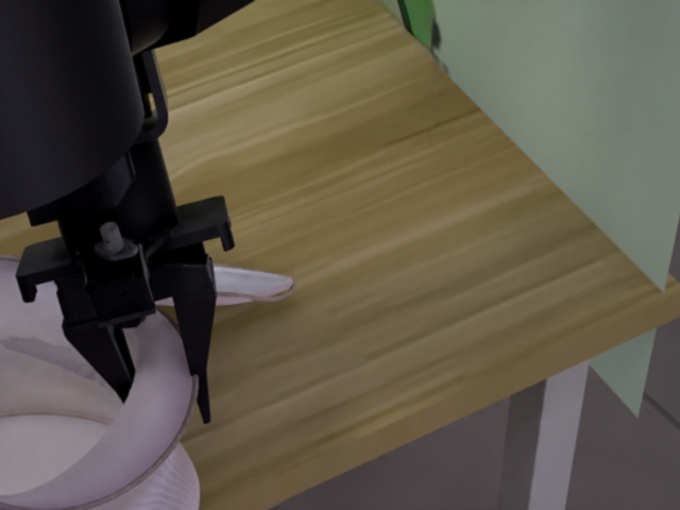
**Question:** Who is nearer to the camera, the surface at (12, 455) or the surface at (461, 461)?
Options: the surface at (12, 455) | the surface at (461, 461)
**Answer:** the surface at (12, 455)

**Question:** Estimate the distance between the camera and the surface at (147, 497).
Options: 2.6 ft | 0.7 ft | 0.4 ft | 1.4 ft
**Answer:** 2.6 ft

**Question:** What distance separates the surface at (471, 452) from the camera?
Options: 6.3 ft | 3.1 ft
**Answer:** 6.3 ft

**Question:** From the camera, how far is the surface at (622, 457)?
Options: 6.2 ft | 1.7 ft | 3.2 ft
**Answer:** 6.2 ft

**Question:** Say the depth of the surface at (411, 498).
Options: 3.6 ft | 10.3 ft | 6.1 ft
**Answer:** 6.1 ft

